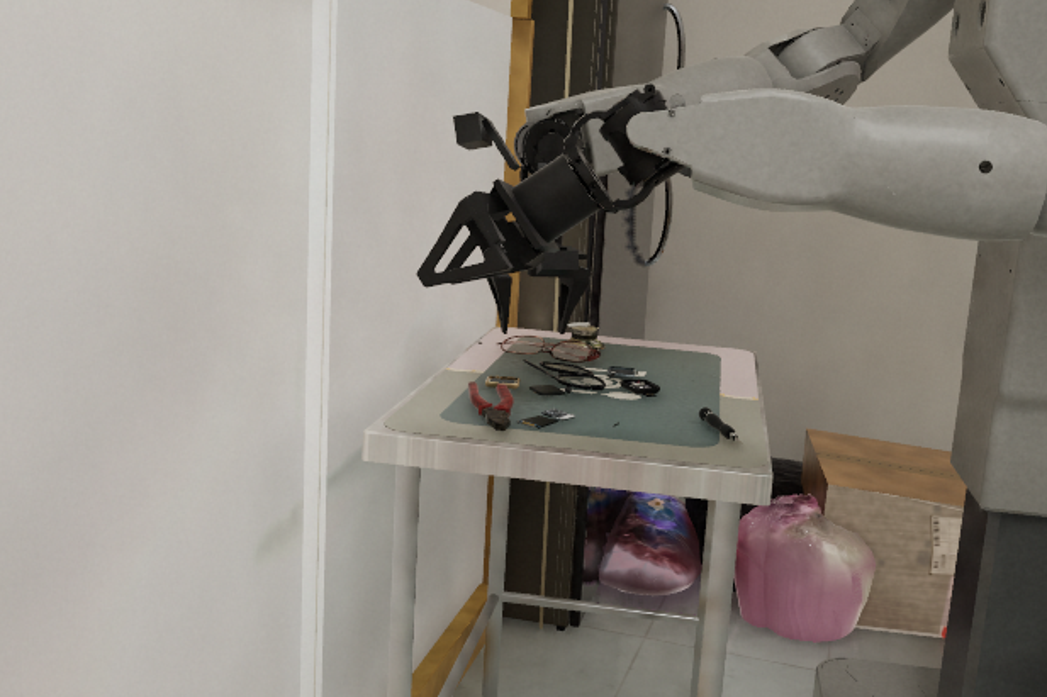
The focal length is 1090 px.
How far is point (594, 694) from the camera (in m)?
1.864
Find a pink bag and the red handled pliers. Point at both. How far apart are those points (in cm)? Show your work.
Pink bag: at (820, 579), depth ≈ 205.2 cm
Red handled pliers: at (484, 407), depth ≈ 122.1 cm
Gap in the image plane ≈ 67.3 cm
Depth gap = 205.2 - 122.1 = 83.1 cm
Straight-line distance = sqrt(gap in the image plane^2 + depth gap^2) = sqrt(67.3^2 + 83.1^2) = 106.9 cm
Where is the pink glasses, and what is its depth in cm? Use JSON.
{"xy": [574, 348], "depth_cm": 152.9}
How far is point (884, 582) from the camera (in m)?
2.139
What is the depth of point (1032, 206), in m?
0.851
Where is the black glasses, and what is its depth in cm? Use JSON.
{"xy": [581, 375], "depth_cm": 140.7}
